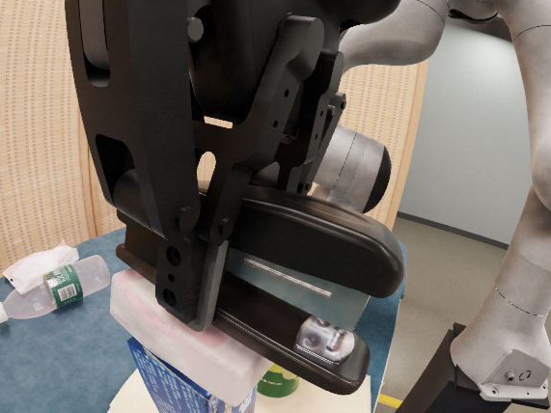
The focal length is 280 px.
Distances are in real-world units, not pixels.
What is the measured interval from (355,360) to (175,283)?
6.8 centimetres

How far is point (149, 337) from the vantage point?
10.1 cm

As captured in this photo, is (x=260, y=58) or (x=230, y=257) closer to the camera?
(x=260, y=58)

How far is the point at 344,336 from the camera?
9.5cm

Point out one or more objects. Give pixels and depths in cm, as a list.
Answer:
- black stapler [318,292]: 8.2 cm
- clear water bottle [47,285]: 33.3 cm

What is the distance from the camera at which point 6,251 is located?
565 mm

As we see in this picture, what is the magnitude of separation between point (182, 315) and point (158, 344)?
0.103ft

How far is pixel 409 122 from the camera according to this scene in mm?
918

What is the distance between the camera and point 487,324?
314mm

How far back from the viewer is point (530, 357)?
255mm

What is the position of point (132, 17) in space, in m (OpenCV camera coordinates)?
(-0.020, -0.028, 0.031)

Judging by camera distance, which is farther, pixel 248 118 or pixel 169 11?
pixel 248 118

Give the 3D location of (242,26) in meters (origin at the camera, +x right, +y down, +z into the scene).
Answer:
(-0.007, -0.041, 0.055)

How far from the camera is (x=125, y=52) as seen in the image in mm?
34

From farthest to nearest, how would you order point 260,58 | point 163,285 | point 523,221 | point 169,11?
1. point 523,221
2. point 163,285
3. point 260,58
4. point 169,11

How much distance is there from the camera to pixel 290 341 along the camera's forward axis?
90 millimetres

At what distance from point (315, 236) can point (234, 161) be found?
0.029m

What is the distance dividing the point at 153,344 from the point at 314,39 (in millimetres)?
123
